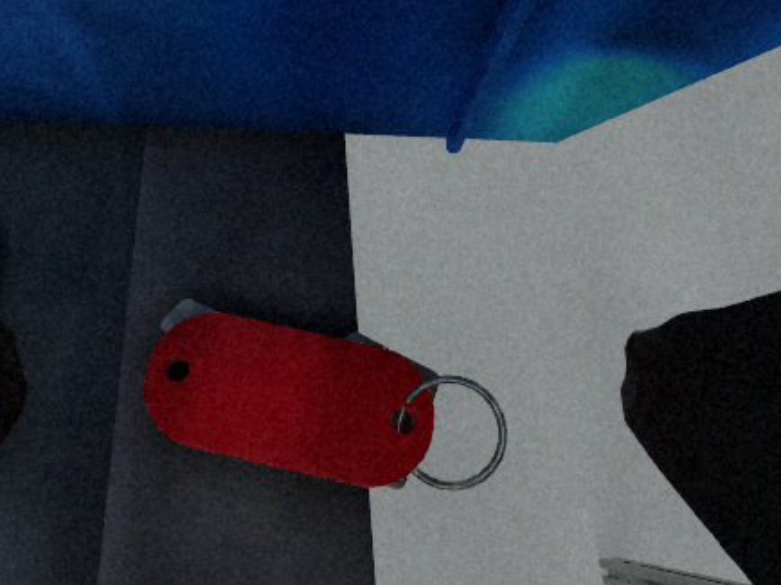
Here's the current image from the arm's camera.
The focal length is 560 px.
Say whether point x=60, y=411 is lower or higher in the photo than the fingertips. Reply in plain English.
Point x=60, y=411 is lower in the photo.

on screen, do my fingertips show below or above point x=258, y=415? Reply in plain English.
In the camera image, the fingertips are above point x=258, y=415.

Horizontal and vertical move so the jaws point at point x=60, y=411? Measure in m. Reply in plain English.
Relative to where the gripper currently aims, point x=60, y=411 lies 0.04 meters left and 0.03 meters down.

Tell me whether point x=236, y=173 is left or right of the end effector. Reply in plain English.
To grasp point x=236, y=173, the jaws have to slide left.

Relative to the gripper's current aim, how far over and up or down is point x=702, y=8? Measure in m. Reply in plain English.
To center point x=702, y=8 on the tool axis, the gripper moves 0.06 meters right and 0.04 meters up.

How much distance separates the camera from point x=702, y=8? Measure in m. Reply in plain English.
From the viewpoint of this photo, point x=702, y=8 is 0.09 meters away.

